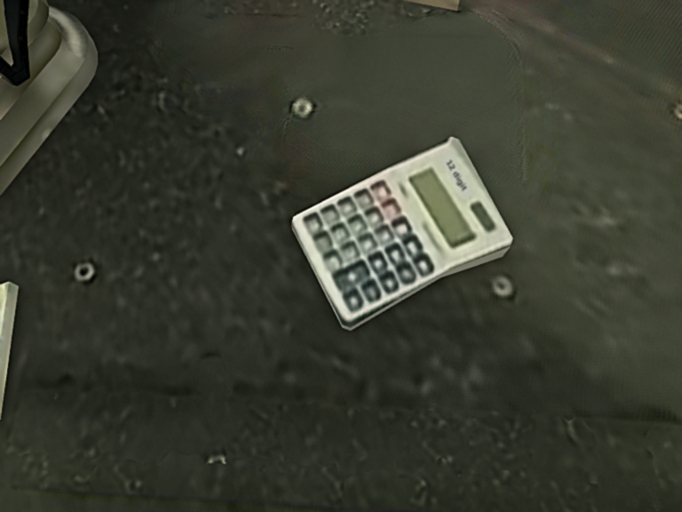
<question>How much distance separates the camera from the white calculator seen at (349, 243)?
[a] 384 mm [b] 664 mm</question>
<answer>[a] 384 mm</answer>
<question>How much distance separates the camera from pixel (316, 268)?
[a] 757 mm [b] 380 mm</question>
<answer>[b] 380 mm</answer>
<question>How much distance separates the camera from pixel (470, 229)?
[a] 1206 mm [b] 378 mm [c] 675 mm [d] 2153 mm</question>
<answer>[b] 378 mm</answer>
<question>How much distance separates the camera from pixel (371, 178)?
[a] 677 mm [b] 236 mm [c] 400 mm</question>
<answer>[c] 400 mm</answer>
